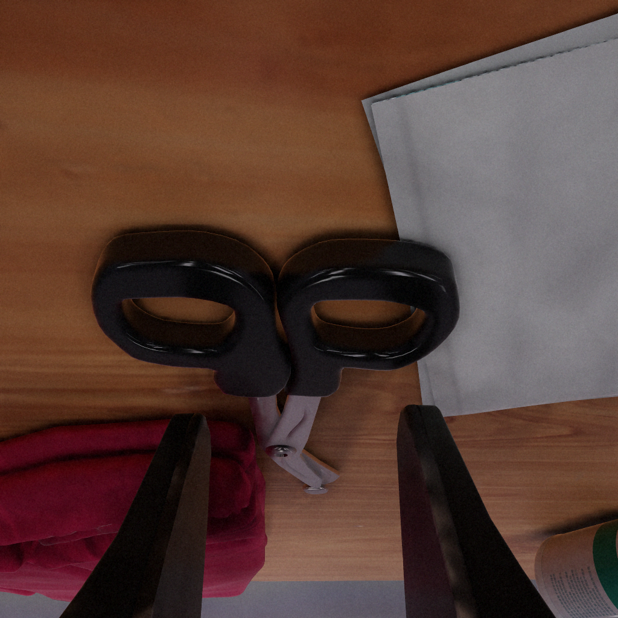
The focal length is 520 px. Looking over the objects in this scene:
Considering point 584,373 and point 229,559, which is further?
point 229,559

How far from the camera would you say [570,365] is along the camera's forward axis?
0.107 metres

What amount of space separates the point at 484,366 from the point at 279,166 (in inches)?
2.51

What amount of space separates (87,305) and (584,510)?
23.3cm

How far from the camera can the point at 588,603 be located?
0.234 m

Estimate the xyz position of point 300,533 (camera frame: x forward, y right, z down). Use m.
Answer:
(0.264, -0.004, 0.114)

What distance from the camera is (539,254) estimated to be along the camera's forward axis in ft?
0.256

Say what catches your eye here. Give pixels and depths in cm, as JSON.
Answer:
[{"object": "scissors", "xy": [152, 265], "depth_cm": 7.2}]

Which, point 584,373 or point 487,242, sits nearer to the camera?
point 487,242

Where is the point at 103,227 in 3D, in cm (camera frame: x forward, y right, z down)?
(7.7, -3.0, -1.2)

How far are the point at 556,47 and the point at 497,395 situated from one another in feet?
0.267

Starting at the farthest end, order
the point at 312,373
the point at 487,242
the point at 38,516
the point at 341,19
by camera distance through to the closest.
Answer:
the point at 38,516, the point at 312,373, the point at 487,242, the point at 341,19

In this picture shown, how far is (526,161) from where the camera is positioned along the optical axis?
6.2cm

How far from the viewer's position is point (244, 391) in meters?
0.108

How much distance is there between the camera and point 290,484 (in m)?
0.190

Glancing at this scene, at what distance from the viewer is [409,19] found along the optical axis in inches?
2.07

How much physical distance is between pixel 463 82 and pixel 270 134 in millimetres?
23

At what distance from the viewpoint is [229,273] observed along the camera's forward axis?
0.073 meters
